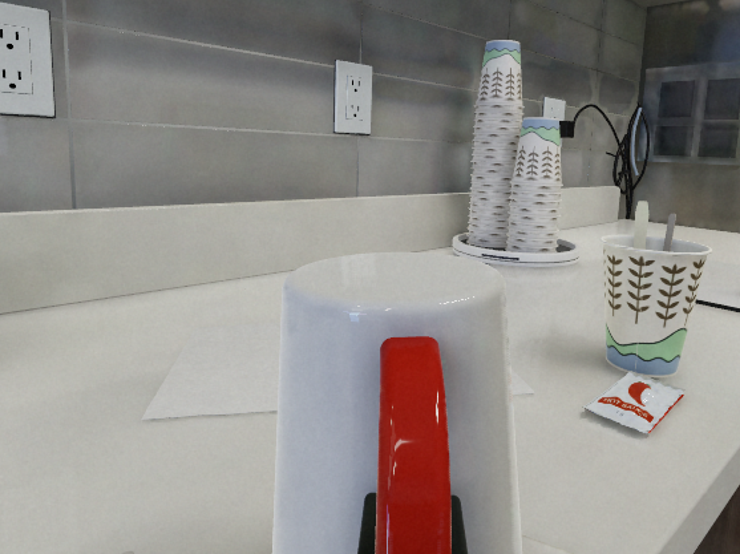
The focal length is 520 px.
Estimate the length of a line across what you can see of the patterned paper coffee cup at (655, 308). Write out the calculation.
Real size ≈ 13.2 cm
Endpoints: (655, 236), (655, 377)
Size in pixels = 377 - 236 = 141 px
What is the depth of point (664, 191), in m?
1.55
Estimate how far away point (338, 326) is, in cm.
15.0
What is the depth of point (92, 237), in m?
0.59
